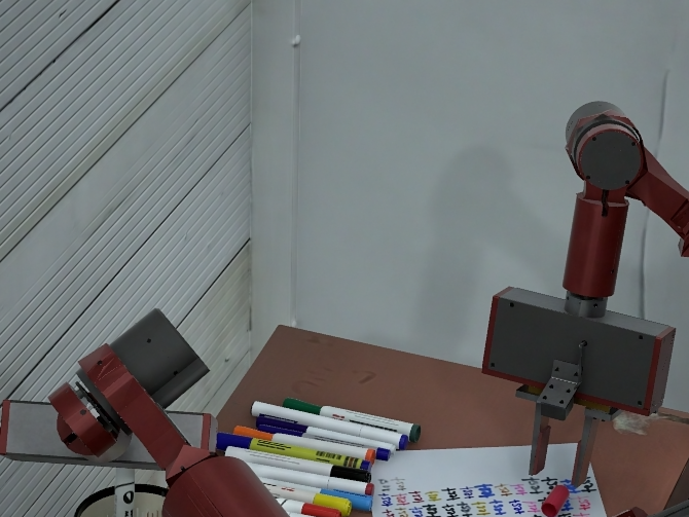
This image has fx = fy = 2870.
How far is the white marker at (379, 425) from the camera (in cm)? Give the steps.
Actual size ~ 9.7 cm
Opposite edges: (319, 413), (420, 434)
Apparent size = sqrt((420 - 319)**2 + (434 - 413)**2) = 103 px
Depth = focal length * actual size / apparent size = 2870 * 9.7 / 103 = 270.3 cm
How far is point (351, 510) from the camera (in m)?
2.589
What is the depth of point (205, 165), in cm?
313.1
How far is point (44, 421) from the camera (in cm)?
220.0
